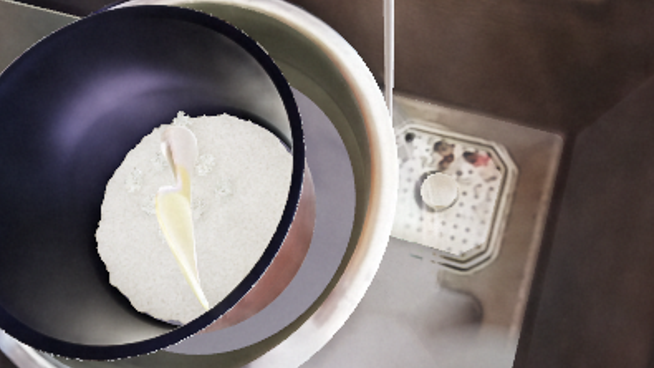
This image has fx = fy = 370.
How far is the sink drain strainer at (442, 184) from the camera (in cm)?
37.3
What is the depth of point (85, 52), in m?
0.273
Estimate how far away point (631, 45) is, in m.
0.254
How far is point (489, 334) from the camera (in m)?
0.327
